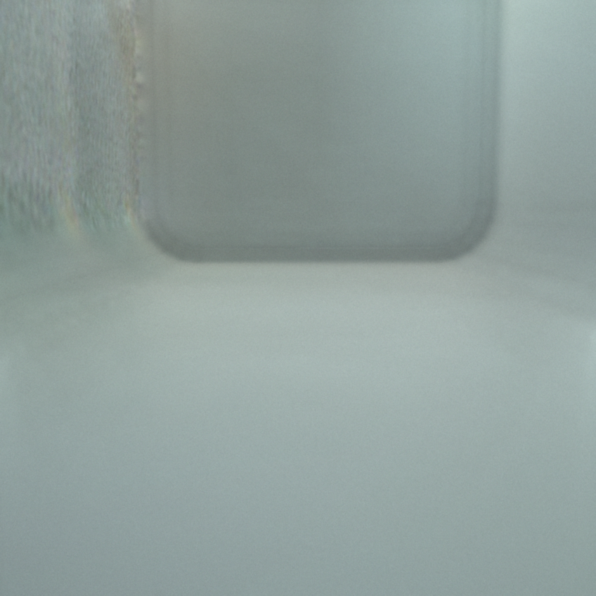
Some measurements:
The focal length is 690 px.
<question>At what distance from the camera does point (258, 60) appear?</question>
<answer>33.3 centimeters</answer>
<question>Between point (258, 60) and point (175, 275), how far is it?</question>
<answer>12.3 centimeters</answer>
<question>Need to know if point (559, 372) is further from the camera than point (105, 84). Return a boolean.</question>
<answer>false</answer>
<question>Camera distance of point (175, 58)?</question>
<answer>33.4 centimeters</answer>
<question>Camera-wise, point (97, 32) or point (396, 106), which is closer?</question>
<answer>point (97, 32)</answer>
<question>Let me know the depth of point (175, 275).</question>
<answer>27.7 centimeters</answer>
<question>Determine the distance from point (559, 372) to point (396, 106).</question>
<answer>24.7 centimeters</answer>
